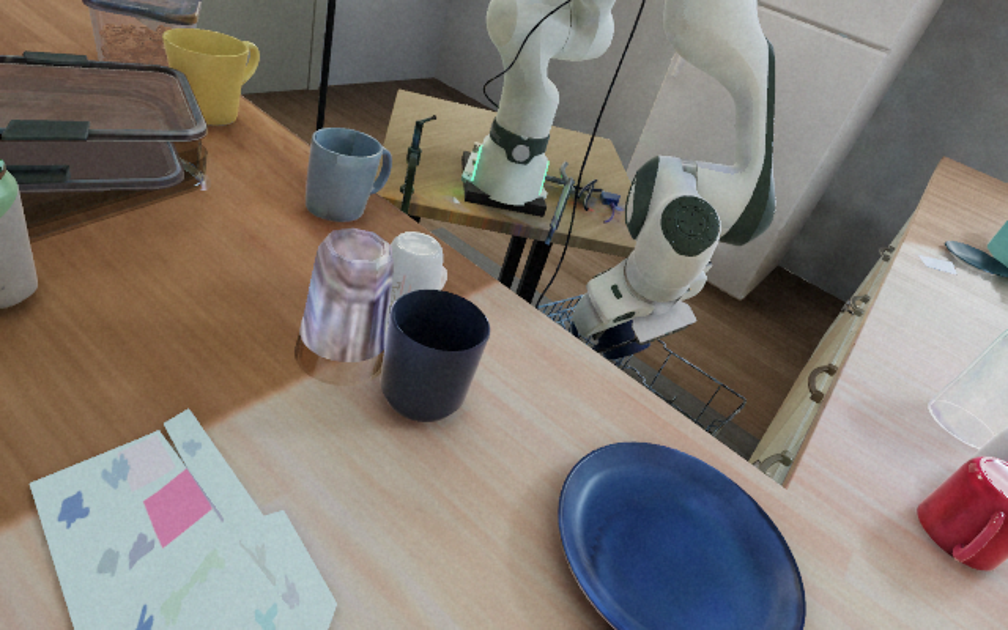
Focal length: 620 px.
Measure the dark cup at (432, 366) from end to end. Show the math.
Physical size ≈ 11.8 cm
Edge pixels: (425, 421), (444, 291)
Size in pixels = sqrt((444 - 425)^2 + (421 - 291)^2) = 131 px
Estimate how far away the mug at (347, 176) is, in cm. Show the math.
Physical size ≈ 12.1 cm
Edge pixels: (341, 221), (354, 130)
Size in pixels = sqrt((354 - 341)^2 + (221 - 130)^2) = 92 px
Depth = focal length * physical size / size in pixels = 620 * 12.1 / 92 = 81.5 cm
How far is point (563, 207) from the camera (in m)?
1.23
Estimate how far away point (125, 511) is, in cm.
42.2
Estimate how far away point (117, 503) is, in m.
0.42
